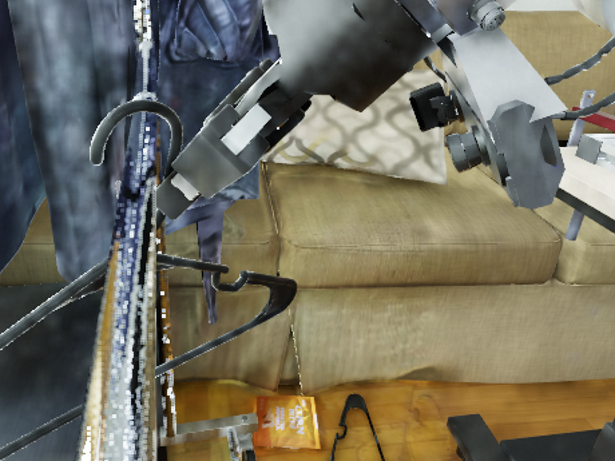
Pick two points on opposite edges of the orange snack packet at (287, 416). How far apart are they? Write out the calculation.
Actual size ~ 12.3 cm
Edge pixels: (286, 447), (288, 395)
Size in pixels = sqrt((288 - 286)**2 + (447 - 395)**2) = 52 px
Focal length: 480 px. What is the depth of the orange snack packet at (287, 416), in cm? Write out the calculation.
Depth = focal length * actual size / size in pixels = 480 * 12.3 / 52 = 113.5 cm
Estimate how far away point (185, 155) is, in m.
0.227
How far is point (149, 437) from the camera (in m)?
0.109
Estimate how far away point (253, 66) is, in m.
0.742
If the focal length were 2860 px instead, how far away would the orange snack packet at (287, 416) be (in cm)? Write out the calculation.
Depth = focal length * actual size / size in pixels = 2860 * 12.3 / 52 = 676.5 cm
